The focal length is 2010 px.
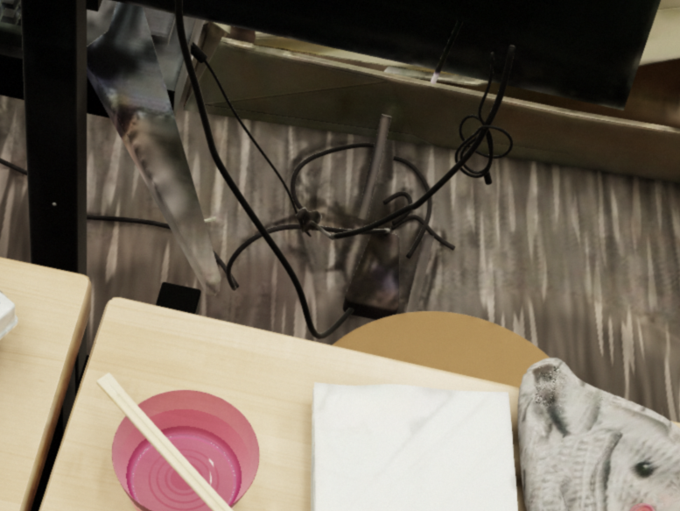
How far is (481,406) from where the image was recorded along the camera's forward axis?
169.0cm

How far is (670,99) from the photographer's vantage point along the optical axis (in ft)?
10.53

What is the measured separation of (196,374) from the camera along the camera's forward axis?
1.72 metres

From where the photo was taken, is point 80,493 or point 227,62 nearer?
point 80,493

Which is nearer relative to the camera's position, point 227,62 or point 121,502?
point 121,502

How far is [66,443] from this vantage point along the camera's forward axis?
1671mm

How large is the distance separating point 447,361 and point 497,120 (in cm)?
95.4

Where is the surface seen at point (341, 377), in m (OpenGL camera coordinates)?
(0.002, -0.105, -1.737)

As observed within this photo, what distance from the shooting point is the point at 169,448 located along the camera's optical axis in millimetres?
1619

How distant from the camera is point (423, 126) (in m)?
3.09

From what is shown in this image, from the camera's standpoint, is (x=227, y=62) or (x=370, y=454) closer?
(x=370, y=454)

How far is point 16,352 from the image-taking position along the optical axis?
171.8cm

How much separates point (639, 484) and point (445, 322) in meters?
0.55

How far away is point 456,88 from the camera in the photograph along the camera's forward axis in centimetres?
301.4

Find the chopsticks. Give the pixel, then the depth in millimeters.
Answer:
[193,480], 1604 millimeters

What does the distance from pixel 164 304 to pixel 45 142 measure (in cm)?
54.1

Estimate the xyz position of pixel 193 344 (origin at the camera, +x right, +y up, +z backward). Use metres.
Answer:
(-0.127, -0.077, -1.741)

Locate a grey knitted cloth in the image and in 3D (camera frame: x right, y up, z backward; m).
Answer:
(636,477), at (0.246, -0.184, -1.665)

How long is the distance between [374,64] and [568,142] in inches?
13.61
